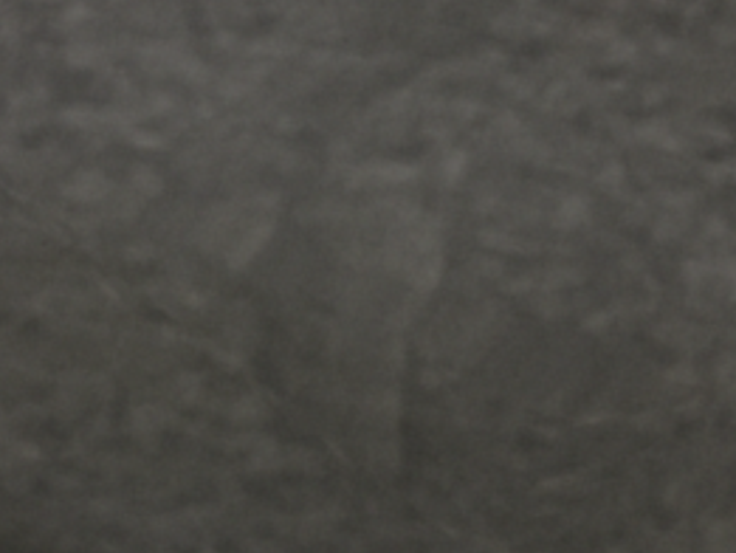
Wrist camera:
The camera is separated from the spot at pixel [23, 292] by 22.1 cm.
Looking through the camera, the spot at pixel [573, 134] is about 22.7 cm away.
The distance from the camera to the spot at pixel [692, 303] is 22.9 cm.
